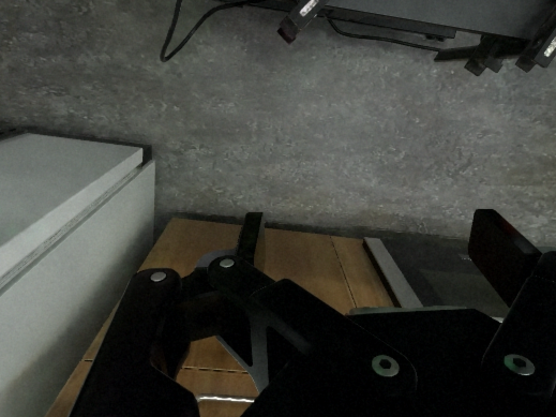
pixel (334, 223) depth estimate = 126 cm
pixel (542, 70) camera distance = 112 cm
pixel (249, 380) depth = 58 cm
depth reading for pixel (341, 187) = 122 cm
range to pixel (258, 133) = 116 cm
